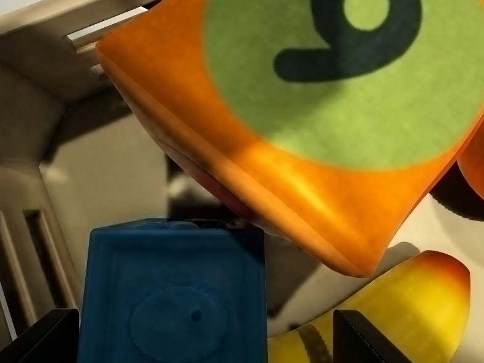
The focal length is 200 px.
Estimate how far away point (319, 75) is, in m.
0.043
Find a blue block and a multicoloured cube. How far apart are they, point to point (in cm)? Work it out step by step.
Blue block: pixel (176, 356), depth ~ 5.8 cm
Multicoloured cube: pixel (275, 66), depth ~ 4.2 cm
Gap across the image ~ 7.9 cm
Depth gap = 5.8 - 4.2 = 1.6 cm
Total distance = sqrt(gap across the image**2 + depth gap**2) = sqrt(7.9**2 + 1.6**2) = 8.1 cm
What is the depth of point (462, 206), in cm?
11.9
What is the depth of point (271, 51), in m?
0.043
